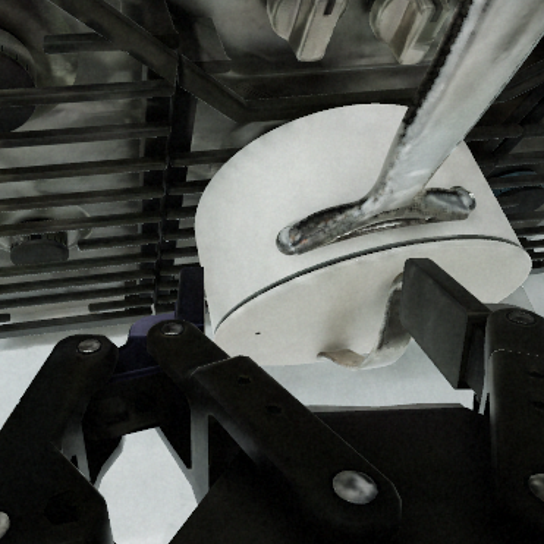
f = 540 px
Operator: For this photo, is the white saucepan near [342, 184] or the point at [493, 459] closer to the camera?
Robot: The point at [493, 459]
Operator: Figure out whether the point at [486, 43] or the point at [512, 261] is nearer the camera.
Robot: The point at [486, 43]
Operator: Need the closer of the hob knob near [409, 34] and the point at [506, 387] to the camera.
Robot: The point at [506, 387]
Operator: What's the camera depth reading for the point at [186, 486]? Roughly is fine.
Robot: 60 centimetres
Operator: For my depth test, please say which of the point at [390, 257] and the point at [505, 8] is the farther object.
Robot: The point at [390, 257]
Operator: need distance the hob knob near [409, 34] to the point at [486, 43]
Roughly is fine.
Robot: 19 centimetres
